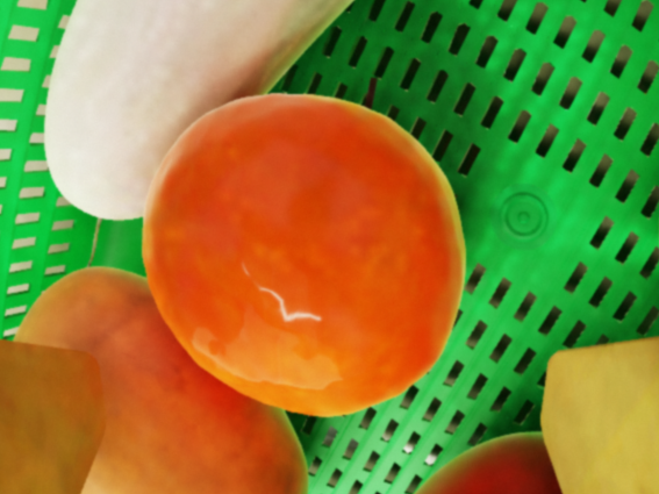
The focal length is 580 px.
1. I need the width of the orange fruit at (251, 279).
To fit around the orange fruit at (251, 279), the fingers should spread 5 centimeters.
2. Who's closer to the camera, the orange fruit at (251, 279) or the green plastic basket at (511, 200)?
Of the orange fruit at (251, 279) and the green plastic basket at (511, 200), the one in front from the camera's view is the orange fruit.
